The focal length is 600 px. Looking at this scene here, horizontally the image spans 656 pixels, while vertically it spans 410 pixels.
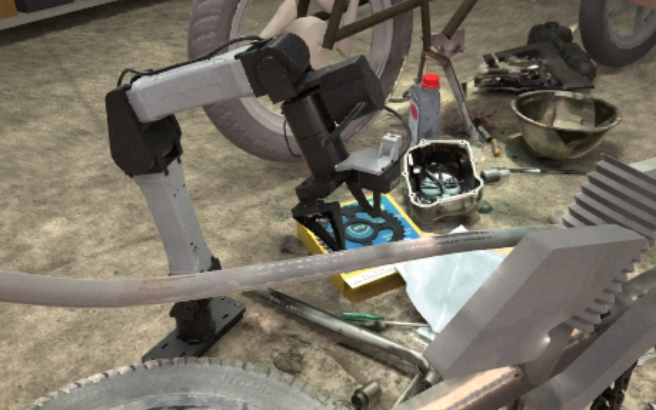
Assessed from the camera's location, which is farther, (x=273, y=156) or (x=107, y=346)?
(x=273, y=156)

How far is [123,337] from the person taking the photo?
107.5 cm

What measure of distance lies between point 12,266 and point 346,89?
911 millimetres

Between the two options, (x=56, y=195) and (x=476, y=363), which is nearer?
(x=476, y=363)

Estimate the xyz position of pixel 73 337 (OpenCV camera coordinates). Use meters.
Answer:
(-0.456, 0.238, 1.076)

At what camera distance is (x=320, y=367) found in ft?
3.307

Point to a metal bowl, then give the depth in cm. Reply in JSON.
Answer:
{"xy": [569, 133], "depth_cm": 151.9}

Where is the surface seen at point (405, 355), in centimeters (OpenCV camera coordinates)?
(12.6, 24.6, 97.8)

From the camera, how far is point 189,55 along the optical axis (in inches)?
50.98

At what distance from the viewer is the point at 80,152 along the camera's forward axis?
171.5cm

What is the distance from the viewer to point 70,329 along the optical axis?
43.12 inches

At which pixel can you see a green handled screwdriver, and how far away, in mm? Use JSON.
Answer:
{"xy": [356, 319], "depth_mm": 1078}

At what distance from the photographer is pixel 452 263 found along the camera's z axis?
1157 mm

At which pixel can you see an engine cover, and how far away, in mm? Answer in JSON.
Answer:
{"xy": [430, 169], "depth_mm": 1515}

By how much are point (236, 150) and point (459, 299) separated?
2.829 ft

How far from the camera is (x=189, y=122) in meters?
1.888

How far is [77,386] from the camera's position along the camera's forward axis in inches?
32.23

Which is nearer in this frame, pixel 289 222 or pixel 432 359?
pixel 432 359

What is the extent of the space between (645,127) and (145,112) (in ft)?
5.208

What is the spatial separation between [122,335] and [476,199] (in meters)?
0.795
